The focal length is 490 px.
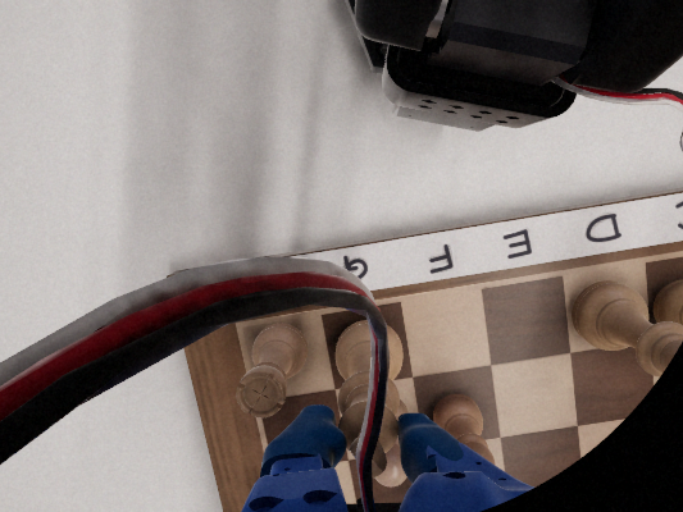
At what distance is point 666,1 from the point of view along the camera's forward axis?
85 millimetres

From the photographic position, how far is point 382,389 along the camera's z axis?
67 mm

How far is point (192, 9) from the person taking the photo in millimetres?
233

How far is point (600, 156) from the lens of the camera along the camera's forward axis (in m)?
0.236

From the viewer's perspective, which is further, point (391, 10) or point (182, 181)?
point (182, 181)

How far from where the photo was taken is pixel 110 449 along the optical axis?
27.4cm

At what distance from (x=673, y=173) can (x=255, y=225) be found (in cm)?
20.8

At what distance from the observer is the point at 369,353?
0.212 meters

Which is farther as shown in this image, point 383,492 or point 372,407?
point 383,492

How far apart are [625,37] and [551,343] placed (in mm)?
176

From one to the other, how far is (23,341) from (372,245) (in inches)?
7.52

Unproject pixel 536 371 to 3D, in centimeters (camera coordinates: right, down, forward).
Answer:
(9.8, 5.8, 24.4)

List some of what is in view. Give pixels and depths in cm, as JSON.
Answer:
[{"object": "light tan rook", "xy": [265, 397], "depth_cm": 19.4}, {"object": "paper strip", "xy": [677, 210], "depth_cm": 22.5}, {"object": "light tan queen", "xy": [610, 305], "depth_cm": 21.7}]

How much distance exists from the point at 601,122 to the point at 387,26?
0.566 ft

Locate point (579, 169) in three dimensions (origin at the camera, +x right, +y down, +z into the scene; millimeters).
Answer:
(117, -42, 238)

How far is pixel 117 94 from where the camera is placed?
0.241 meters

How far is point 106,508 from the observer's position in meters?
0.281

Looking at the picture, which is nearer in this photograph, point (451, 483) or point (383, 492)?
point (451, 483)
